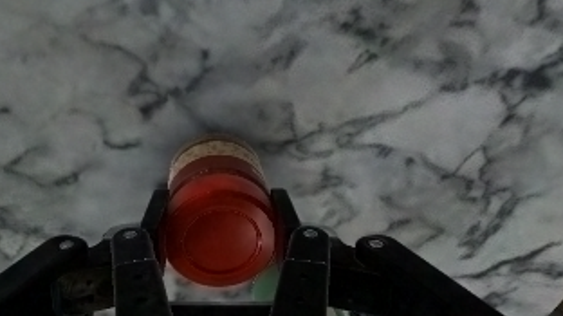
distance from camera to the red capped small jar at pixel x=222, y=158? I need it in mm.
168 millimetres
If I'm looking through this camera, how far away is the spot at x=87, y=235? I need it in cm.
21.7 centimetres
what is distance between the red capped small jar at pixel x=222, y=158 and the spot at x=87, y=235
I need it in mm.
106 millimetres
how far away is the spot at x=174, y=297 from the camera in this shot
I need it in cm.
25.2 centimetres
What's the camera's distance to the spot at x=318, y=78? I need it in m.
0.207 metres
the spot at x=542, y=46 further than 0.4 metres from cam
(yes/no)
no
